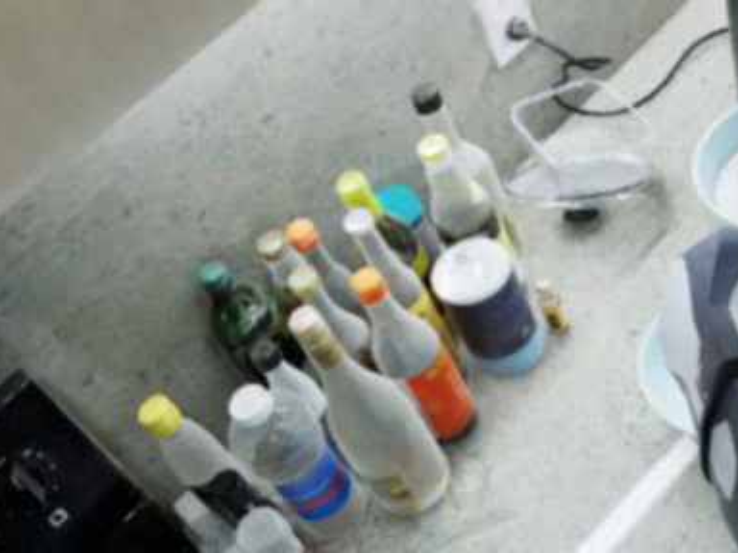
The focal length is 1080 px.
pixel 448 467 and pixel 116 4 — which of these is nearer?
pixel 116 4

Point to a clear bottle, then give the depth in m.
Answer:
(335, 498), 1.102 m

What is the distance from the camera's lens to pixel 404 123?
124.8cm

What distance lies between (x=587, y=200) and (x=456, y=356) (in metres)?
0.22

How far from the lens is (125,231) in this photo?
107.0 centimetres

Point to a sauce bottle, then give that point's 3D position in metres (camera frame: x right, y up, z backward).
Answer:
[442, 413], at (0.076, -0.142, -1.116)

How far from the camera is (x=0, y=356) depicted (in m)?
1.04

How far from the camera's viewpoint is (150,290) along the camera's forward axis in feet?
3.67

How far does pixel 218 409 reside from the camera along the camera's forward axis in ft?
4.07

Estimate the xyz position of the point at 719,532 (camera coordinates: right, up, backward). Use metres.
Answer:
(0.319, -0.234, -0.988)

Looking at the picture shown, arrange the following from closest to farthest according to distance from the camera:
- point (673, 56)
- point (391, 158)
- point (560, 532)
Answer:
point (560, 532) → point (391, 158) → point (673, 56)

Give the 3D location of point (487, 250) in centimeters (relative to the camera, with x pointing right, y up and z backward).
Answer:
(12.4, 2.7, -113.5)

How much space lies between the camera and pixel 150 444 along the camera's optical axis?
3.931ft

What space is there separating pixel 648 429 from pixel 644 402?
0.03 m

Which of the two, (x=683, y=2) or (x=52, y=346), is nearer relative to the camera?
(x=52, y=346)

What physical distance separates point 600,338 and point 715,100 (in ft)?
1.24

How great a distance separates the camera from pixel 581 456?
3.588ft

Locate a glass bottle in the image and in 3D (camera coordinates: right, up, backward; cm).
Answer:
(377, 457), at (0.8, -17.6, -104.6)

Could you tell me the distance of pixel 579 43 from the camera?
1.38m

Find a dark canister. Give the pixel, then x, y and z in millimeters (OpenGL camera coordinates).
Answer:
[491,285], at (124, -9, -1103)

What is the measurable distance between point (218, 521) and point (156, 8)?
692 mm
